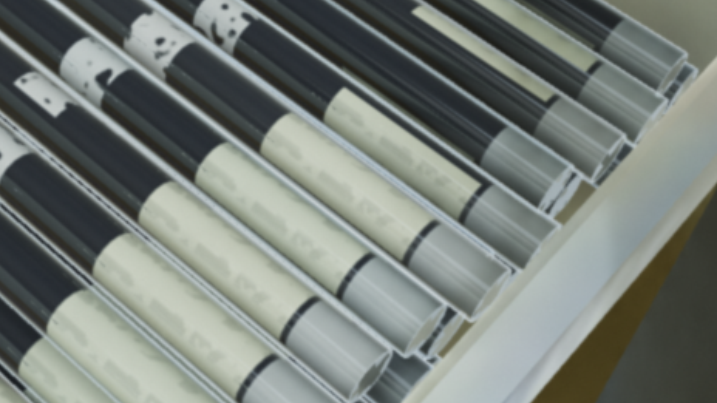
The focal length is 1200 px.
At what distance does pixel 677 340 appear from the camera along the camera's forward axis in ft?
0.28

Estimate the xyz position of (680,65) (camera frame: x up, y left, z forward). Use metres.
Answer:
(0.023, -0.054, 0.206)

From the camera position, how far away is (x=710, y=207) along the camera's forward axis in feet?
0.26

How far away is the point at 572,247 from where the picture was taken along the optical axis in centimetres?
10.8

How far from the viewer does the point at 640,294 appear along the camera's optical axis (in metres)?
0.20

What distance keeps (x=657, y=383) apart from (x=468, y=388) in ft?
0.06

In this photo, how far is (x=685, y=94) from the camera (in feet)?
0.40

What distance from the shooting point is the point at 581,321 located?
0.11 meters

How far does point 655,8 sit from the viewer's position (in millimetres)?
215

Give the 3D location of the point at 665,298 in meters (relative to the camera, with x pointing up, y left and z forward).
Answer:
(-0.007, -0.022, 0.089)

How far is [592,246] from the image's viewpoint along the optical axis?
0.11 metres

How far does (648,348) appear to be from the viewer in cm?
9.3

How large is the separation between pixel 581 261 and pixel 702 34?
0.382ft

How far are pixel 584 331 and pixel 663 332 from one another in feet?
0.07

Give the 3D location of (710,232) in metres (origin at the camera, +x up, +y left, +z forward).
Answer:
(-0.002, -0.023, 0.080)
